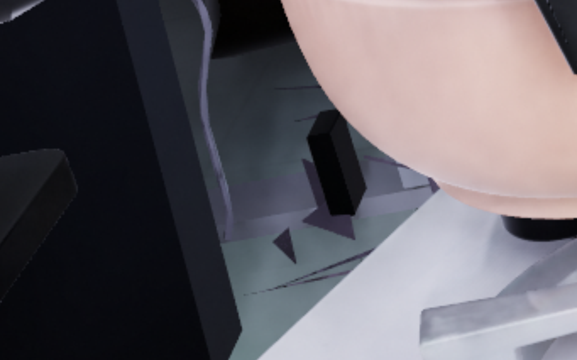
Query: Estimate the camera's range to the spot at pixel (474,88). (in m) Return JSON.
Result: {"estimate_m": 0.450}
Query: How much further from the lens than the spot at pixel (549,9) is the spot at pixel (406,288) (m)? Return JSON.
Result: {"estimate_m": 0.166}
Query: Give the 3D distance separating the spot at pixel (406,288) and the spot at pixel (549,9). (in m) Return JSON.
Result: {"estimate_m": 0.176}
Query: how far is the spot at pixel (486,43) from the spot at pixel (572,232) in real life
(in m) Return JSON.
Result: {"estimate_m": 0.159}
